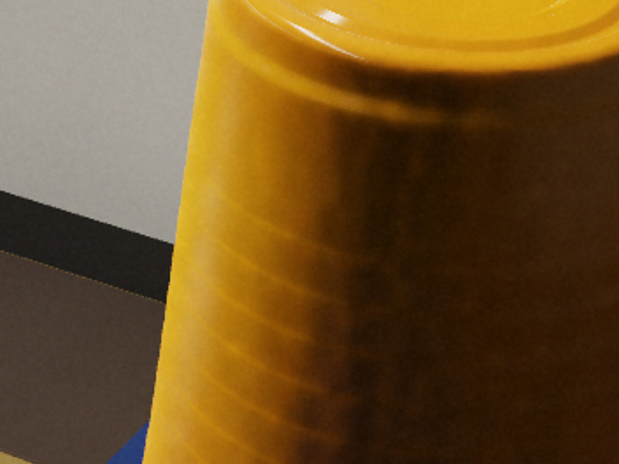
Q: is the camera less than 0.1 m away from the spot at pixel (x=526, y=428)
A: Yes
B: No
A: B
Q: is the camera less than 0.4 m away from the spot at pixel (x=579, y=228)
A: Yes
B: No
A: A
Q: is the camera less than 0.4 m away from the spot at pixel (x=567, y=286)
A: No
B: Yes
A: B
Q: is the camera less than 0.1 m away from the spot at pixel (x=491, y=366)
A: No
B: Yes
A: A
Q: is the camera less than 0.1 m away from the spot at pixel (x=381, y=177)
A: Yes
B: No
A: B
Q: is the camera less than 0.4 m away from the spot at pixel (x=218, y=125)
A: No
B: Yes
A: B
